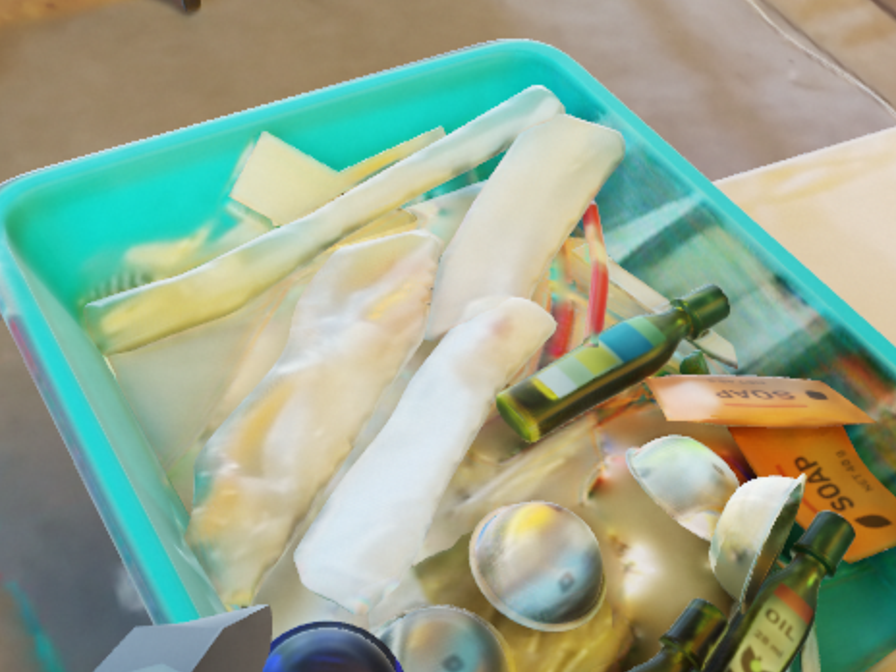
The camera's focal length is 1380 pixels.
Before I do anything, I need to know how wide the bowl at (560,574) is. I need it in centimeters.
Answer:
roughly 5.2 cm
Before I do anything, I need to know how wide the dark green bottle at (649,340) is. I need it in centimeters.
Answer:
roughly 2.7 cm
Work out how far the bowl at (560,574) is from the camera's viewpoint. I need it in centimeters.
Answer:
Roughly 52.5 cm.
Range to the soap packet at (721,404)? I need it in centimeters.
Answer:
The camera is 58.1 cm from the soap packet at (721,404).
Tell me the distance from the camera to the dark green bottle at (649,340). I need it in centimeters.
Answer:
About 60.0 cm.
